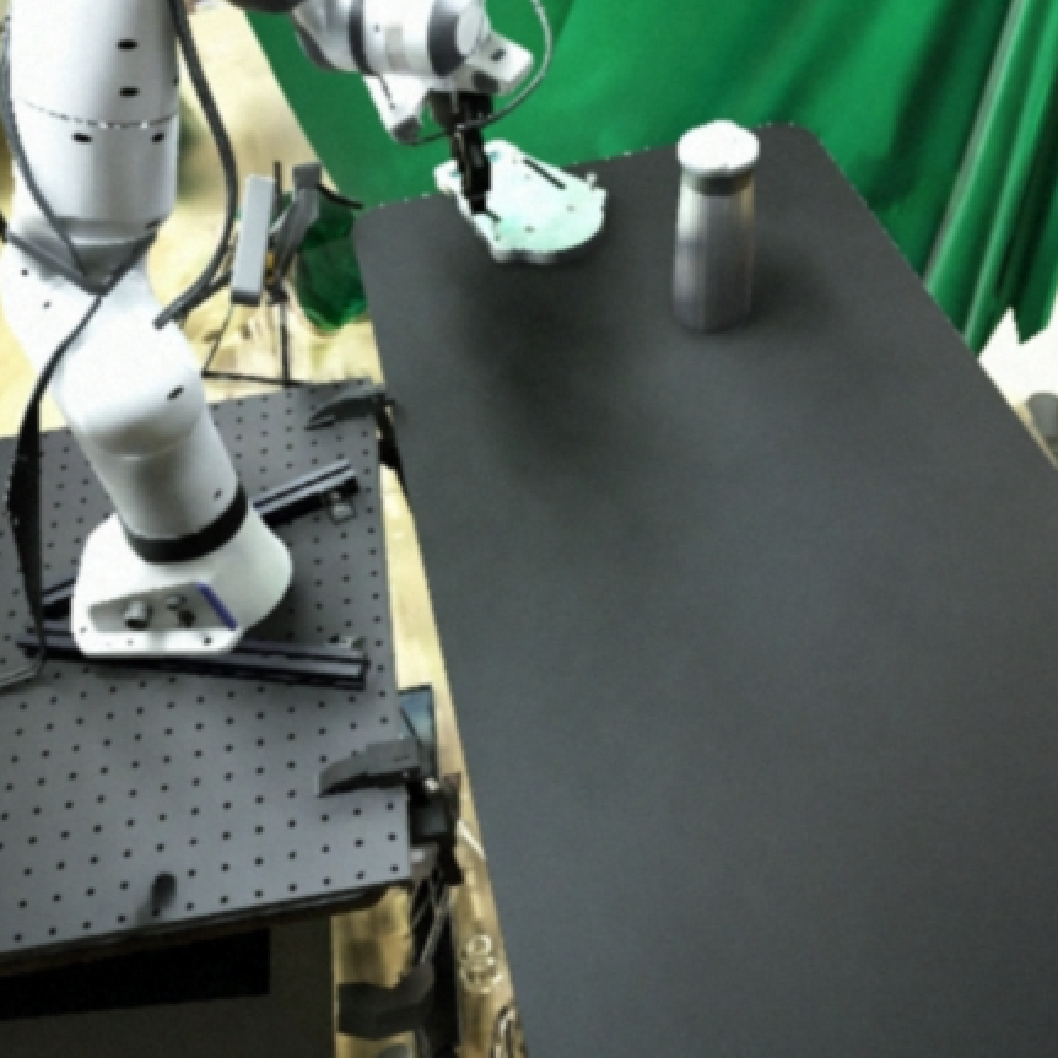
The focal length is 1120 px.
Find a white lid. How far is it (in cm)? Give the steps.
Position in the image: (730, 148)
Edges: (678, 148), (757, 148)
Size in pixels = 757 - 678 = 79 px
Real size ≈ 8.6 cm
Depth = focal length × real size / size in pixels = 1120 × 8.6 / 79 = 121.9 cm
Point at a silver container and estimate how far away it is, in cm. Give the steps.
Position in the image: (710, 227)
Edges: (675, 249), (752, 249)
Size in pixels = 752 - 675 = 77 px
Real size ≈ 9.0 cm
Depth = focal length × real size / size in pixels = 1120 × 9.0 / 77 = 130.9 cm
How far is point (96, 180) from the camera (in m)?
0.770
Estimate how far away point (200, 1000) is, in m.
1.287
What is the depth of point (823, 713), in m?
1.045
